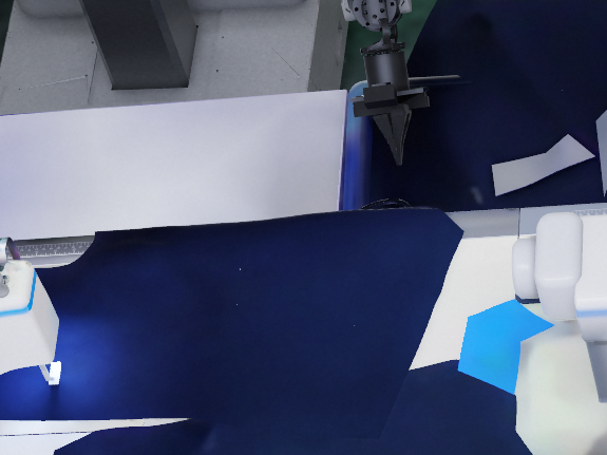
I'd like to know the distance between the sewing machine seen at column 12, row 326 and the large navy fabric panel seen at column 241, row 315. Answer in meters. Just the number.
0.32
Estimate how far from the lens the large navy fabric panel seen at column 241, row 315 is. Answer in meters. Just the number.
4.14
Tell me the distance from the viewpoint to the white strip seen at column 506, row 176. Answer in meters. Just the number.
4.55
What's the z-distance of the bright blue cloth seen at column 488, row 361 from the camera? Answer in meters. Just the number.
4.02
Is the distance from the camera to the surface at column 33, row 296 smaller than the distance from the camera to the surface at column 543, row 15? True or false?
true
whats closer to the camera the surface at column 588, row 157 or the surface at column 504, row 452
surface at column 504, row 452
How far is the surface at column 595, row 434 from me, looking through this camera? Answer in meters. Just the number.
3.93
What's the distance to the sewing machine seen at column 12, row 326 from the camera position? Answer in meters. Just the number.
3.98
